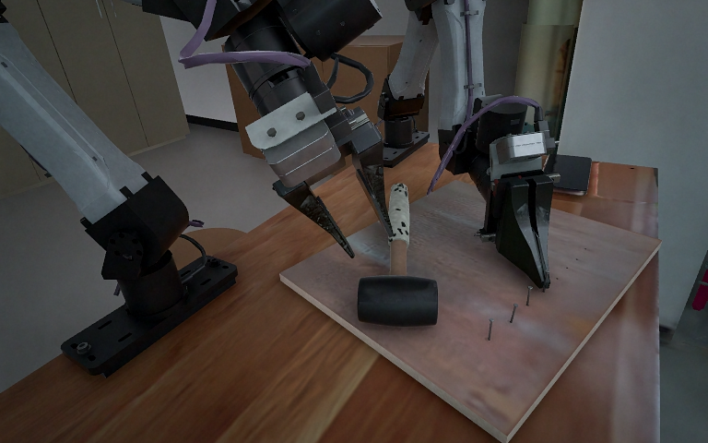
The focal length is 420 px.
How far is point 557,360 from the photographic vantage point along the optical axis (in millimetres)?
393

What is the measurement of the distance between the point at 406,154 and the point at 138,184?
23.38 inches

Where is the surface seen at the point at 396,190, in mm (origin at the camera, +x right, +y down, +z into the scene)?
(64, -46, 622)

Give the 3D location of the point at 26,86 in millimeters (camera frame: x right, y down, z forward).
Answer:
(-291, -120, 370)

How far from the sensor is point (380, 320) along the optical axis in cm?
42.5

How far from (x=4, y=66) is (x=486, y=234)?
20.78 inches

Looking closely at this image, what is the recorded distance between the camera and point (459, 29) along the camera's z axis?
574mm

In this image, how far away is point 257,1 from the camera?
316mm

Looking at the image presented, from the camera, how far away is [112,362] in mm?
428

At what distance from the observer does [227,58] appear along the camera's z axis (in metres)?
0.221

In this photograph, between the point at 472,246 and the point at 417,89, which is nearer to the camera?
the point at 472,246

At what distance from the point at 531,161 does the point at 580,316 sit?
178 millimetres

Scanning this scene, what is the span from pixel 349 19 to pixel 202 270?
0.362 m

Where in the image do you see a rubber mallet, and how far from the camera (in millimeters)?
(374, 293), 422 millimeters

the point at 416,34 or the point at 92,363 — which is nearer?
the point at 92,363

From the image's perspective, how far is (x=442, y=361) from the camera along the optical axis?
40.2 centimetres

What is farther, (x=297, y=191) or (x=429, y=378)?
(x=429, y=378)

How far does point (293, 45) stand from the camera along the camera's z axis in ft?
1.117
